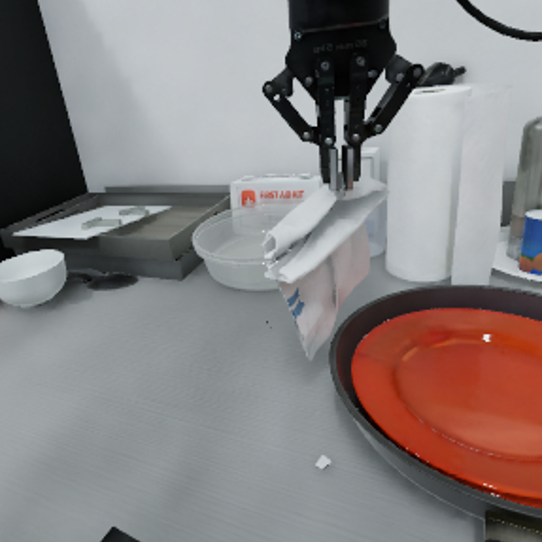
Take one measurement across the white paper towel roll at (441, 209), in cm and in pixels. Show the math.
Physical span ≈ 28.3 cm
Edge pixels: (435, 280), (453, 85)
Span in pixels = √((453 − 435)² + (280 − 85)²) = 196 px
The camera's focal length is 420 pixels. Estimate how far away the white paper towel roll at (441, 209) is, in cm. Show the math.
Distance = focal length × physical span ÷ span in pixels = 420 × 28.3 ÷ 196 = 60.6 cm
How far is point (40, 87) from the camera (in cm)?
105.7
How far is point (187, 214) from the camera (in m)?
0.98
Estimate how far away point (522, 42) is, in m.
0.69
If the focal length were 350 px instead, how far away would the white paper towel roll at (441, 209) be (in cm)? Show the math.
Distance = focal length × physical span ÷ span in pixels = 350 × 28.3 ÷ 196 = 50.5 cm
